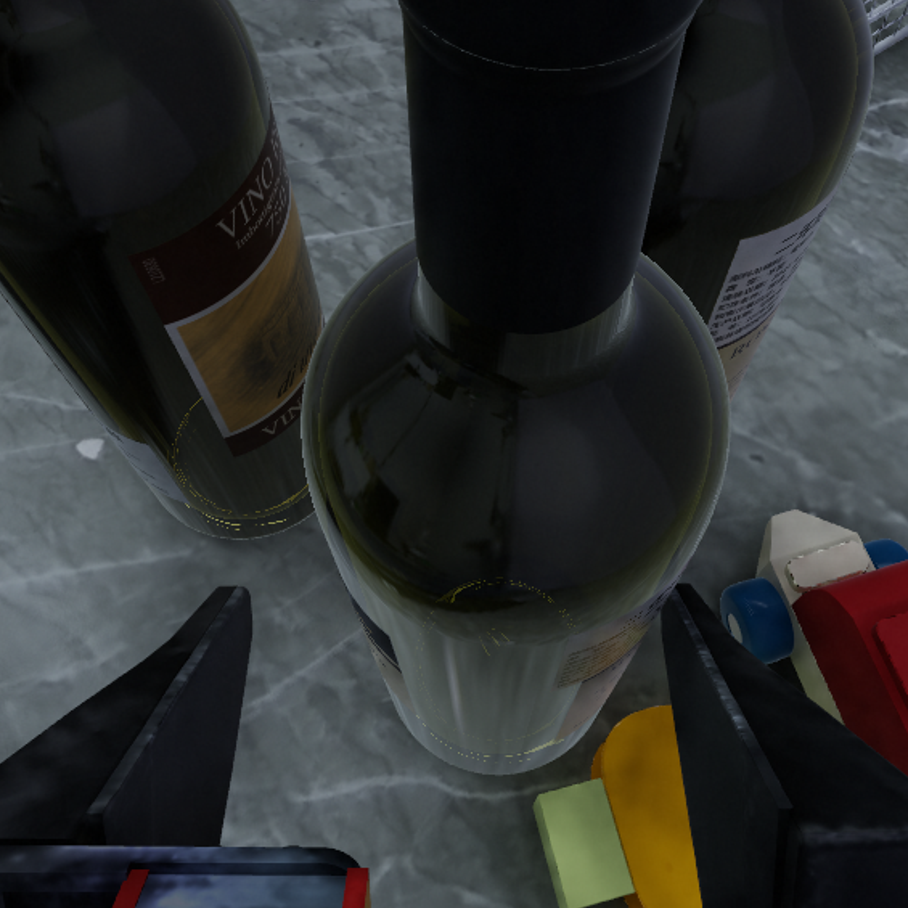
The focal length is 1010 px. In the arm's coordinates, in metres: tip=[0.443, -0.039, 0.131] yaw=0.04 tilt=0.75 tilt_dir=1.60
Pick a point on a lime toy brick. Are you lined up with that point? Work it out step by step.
Lime toy brick: pixel (592, 870)
Where the gripper would land if lowered straight down: (465, 738)
Gap right in the image: about 0.036 m
Gap up in the image: about -0.039 m
Image right, in the arm's axes = (cos(yaw), sin(yaw)) = (cos(0.04), sin(0.04)) = (0.999, 0.040)
Image up, in the arm's axes = (-sin(yaw), cos(yaw)) = (-0.040, 0.999)
Move = gap right * image right + gap up * image up = 0.036 * (0.999, 0.040) + (-0.039) * (-0.040, 0.999) = (0.038, -0.038) m
Goal = tip + move = (0.443, -0.039) + (0.038, -0.038) = (0.481, -0.077) m
Length of the move = sqrt(0.038^2 + (-0.038)^2) = 0.054 m
Lined up (within 0.02 m)? 0.054 >= 0.02, so no
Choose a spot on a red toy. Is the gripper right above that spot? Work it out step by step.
Red toy: pixel (876, 678)
Where the gripper would land if lowered straight down: (465, 738)
Gap right in the image: about 0.113 m
Gap up in the image: about 0.007 m
Image right, in the arm's axes = (cos(yaw), sin(yaw)) = (cos(0.04), sin(0.04)) = (0.999, 0.040)
Image up, in the arm's axes = (-sin(yaw), cos(yaw)) = (-0.040, 0.999)
Move = gap right * image right + gap up * image up = 0.113 * (0.999, 0.040) + 0.007 * (-0.040, 0.999) = (0.113, 0.012) m
Goal = tip + move = (0.443, -0.039) + (0.113, 0.012) = (0.556, -0.027) m
Length of the move = sqrt(0.113^2 + 0.012^2) = 0.114 m
Lined up (within 0.02 m)? 0.114 >= 0.02, so no
